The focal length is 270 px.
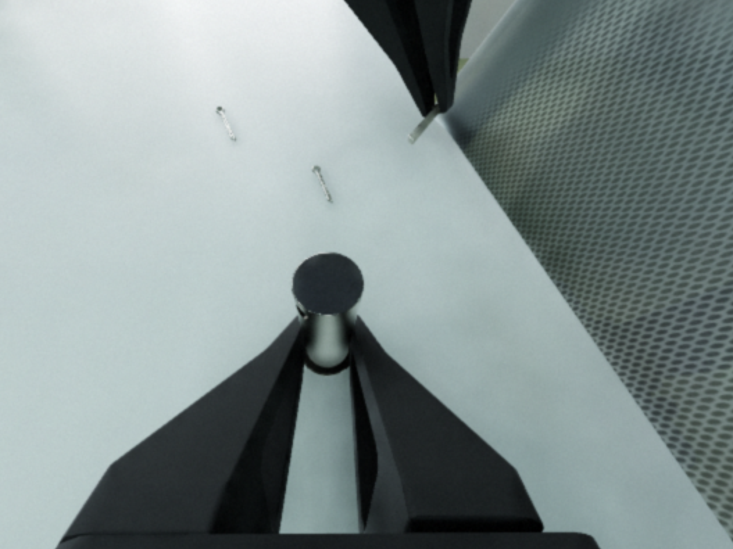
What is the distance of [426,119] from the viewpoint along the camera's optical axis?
14.0 centimetres

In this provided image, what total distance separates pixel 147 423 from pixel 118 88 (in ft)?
1.01

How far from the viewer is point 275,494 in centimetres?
8.0

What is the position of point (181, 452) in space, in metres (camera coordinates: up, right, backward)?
(-0.028, -0.030, -0.043)

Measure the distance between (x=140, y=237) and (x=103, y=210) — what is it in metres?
0.04

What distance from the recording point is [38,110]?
0.20 m

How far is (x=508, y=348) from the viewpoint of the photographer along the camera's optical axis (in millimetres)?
154

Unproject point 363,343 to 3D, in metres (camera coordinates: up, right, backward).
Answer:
(-0.021, -0.002, -0.087)

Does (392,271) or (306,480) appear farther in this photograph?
(392,271)

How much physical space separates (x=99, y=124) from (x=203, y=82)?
0.10m

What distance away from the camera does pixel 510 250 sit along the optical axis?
187 mm

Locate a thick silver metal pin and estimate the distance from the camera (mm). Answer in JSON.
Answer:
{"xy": [324, 307], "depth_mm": 66}

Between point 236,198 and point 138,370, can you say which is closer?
point 138,370

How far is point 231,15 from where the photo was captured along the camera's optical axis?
13.33 inches

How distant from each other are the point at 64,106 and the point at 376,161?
282 millimetres

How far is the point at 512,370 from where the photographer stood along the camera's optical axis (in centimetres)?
14.8

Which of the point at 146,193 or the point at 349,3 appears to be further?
the point at 146,193

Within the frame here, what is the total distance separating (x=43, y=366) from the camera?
118 millimetres
